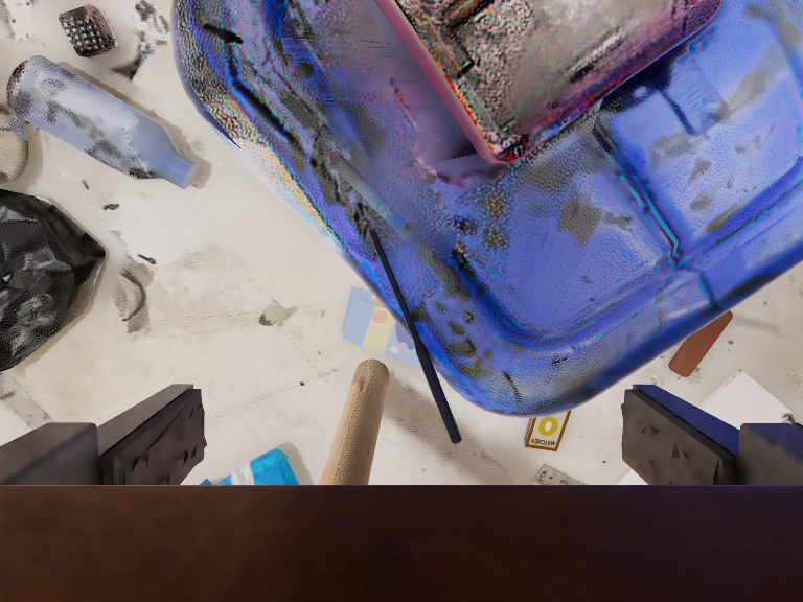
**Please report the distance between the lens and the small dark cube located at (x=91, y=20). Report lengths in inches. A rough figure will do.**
Roughly 22 inches from the viewpoint.

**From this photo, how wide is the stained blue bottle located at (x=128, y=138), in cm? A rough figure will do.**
Close to 6 centimetres.

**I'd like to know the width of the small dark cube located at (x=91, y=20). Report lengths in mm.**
Around 38 millimetres across.

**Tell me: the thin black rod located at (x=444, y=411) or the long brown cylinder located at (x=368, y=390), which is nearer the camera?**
It looks like the thin black rod is nearer.

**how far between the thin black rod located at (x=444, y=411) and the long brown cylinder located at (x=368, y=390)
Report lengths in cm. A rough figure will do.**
Around 32 centimetres, point to point.

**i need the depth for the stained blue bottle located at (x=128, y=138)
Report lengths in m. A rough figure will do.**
0.54 metres.

